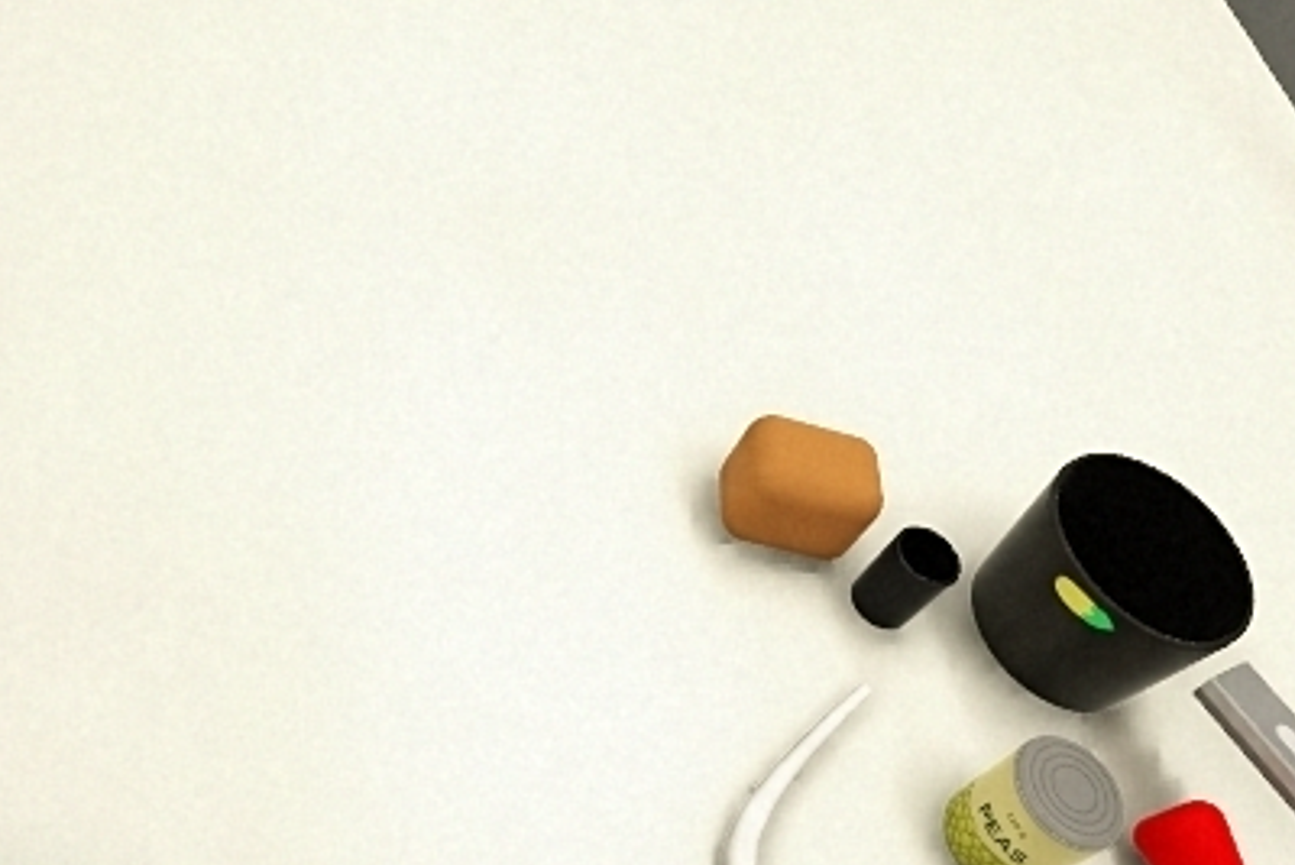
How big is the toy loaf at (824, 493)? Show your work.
Real span ≈ 6.9 cm
Edge pixels: (721, 468), (883, 508)
Span in the image = √((883 - 721)² + (508 - 468)²) = 167 px
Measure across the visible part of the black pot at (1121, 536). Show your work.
Real span ≈ 11.0 cm
Edge pixels: (1019, 683), (1200, 502)
Span in the image = √((1200 - 1019)² + (683 - 502)²) = 256 px
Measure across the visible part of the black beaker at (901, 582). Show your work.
Real span ≈ 4.7 cm
Edge pixels: (864, 620), (945, 539)
Span in the image = √((945 - 864)² + (620 - 539)²) = 115 px
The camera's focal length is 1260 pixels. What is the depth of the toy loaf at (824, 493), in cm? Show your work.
Depth = focal length · real span / span in the image = 1260 · 6.9 / 167 = 52.1 cm
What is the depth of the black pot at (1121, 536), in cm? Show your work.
Depth = focal length · real span / span in the image = 1260 · 11.0 / 256 = 54.1 cm
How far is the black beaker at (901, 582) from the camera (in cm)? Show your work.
Depth = focal length · real span / span in the image = 1260 · 4.7 / 115 = 51.5 cm
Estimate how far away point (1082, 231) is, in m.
0.77
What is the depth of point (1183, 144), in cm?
88.0
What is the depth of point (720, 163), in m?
0.70
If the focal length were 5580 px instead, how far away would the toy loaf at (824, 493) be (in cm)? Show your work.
Depth = focal length · real span / span in the image = 5580 · 6.9 / 167 = 230.6 cm
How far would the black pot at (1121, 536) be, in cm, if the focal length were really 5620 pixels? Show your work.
Depth = focal length · real span / span in the image = 5620 · 11.0 / 256 = 241.5 cm
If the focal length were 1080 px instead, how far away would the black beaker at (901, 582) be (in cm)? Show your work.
Depth = focal length · real span / span in the image = 1080 · 4.7 / 115 = 44.1 cm
